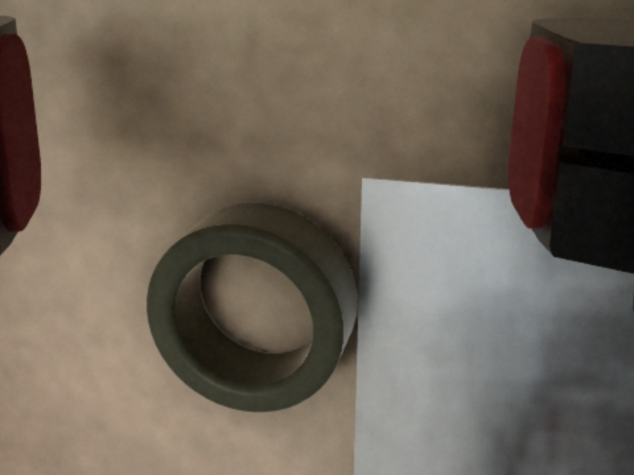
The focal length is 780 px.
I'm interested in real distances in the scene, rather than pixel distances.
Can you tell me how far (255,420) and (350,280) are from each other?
61 millimetres

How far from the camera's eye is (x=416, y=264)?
0.673 feet

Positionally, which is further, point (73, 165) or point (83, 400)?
point (83, 400)

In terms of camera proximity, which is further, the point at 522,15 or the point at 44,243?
the point at 44,243

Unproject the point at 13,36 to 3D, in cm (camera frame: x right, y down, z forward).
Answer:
(-5.6, -3.7, 14.3)

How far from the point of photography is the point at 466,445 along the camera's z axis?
220 mm

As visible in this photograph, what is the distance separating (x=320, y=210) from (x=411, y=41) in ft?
0.165

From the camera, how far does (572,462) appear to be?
0.214 metres

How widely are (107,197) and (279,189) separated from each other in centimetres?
5.2

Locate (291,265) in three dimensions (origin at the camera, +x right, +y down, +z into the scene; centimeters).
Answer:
(-0.6, 0.7, 19.2)

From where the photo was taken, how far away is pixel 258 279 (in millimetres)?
221

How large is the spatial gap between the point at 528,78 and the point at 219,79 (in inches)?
3.35

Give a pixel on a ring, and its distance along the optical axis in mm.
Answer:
(241,232), 192 mm

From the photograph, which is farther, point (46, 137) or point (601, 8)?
point (46, 137)

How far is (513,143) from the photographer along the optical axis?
0.536ft

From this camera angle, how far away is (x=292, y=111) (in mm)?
202

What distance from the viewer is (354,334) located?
8.66 inches

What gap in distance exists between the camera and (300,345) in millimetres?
226
